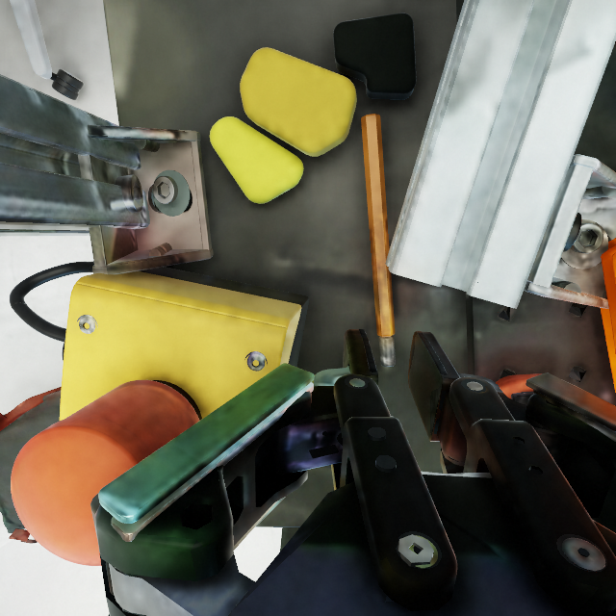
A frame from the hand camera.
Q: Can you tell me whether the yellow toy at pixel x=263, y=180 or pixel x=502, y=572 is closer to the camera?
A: pixel x=502, y=572
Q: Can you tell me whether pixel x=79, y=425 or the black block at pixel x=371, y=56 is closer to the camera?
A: pixel x=79, y=425
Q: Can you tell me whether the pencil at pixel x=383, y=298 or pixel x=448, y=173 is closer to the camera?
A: pixel x=448, y=173
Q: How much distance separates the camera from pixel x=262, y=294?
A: 17.8 centimeters
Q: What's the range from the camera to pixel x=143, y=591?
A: 7.9 centimeters
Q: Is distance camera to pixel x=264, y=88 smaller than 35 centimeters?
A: yes
